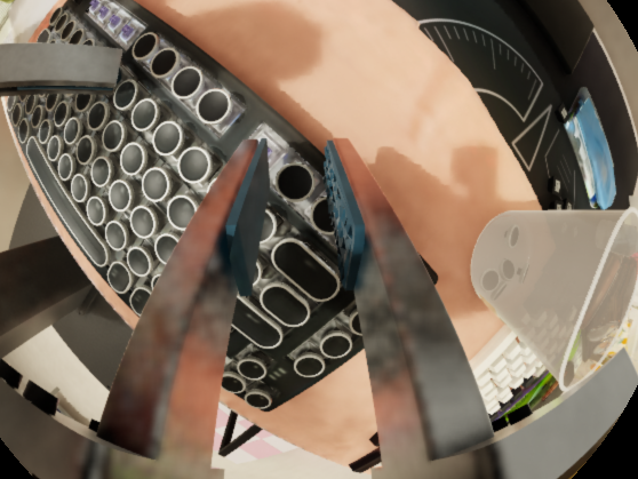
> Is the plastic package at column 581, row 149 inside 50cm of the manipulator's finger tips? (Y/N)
Y
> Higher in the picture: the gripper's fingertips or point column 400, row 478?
the gripper's fingertips
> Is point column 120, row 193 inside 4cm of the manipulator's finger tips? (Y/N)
N
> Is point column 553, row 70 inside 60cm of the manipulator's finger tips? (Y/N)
Y
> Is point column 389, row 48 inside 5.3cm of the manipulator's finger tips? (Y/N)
N
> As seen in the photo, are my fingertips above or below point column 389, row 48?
below
